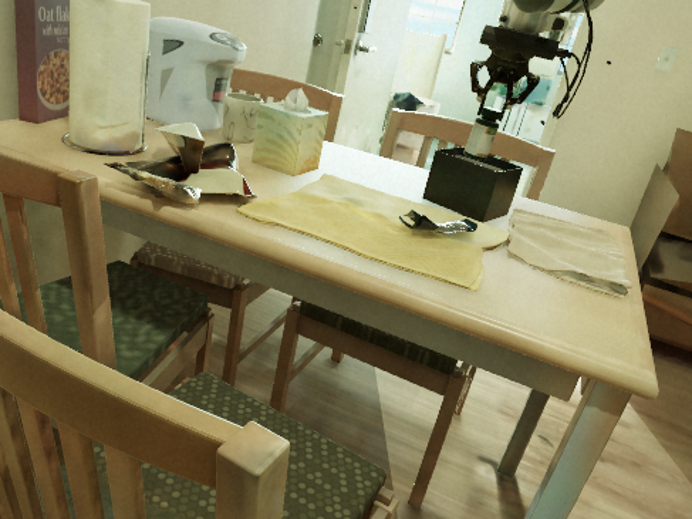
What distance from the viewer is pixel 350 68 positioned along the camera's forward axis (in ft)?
8.501

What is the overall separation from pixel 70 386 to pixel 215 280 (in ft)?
3.683

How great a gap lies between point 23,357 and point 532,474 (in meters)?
1.635

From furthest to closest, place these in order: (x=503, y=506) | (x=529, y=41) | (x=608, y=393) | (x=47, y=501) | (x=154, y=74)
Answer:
(x=503, y=506) → (x=154, y=74) → (x=529, y=41) → (x=608, y=393) → (x=47, y=501)

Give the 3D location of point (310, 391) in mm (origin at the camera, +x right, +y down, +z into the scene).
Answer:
(-115, 422, 1859)

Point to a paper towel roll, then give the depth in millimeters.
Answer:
(104, 110), 1120 millimeters

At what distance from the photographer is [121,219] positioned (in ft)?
3.549

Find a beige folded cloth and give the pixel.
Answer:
(569,260)

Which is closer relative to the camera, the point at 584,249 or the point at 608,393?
the point at 608,393

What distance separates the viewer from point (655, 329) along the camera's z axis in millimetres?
2600

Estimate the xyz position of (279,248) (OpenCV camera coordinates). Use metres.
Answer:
(-0.106, -0.017, 0.917)

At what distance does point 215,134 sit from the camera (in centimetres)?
146.4

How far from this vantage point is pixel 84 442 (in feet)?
1.429

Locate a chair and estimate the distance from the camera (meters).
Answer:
(120, 337), 1.156 meters

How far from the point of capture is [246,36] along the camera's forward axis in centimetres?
209.5

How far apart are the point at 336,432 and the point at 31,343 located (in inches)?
55.00

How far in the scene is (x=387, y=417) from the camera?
182.6cm

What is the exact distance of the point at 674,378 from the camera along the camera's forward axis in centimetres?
245.1

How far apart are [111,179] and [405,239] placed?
53.4 cm

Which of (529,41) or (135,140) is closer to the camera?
(529,41)
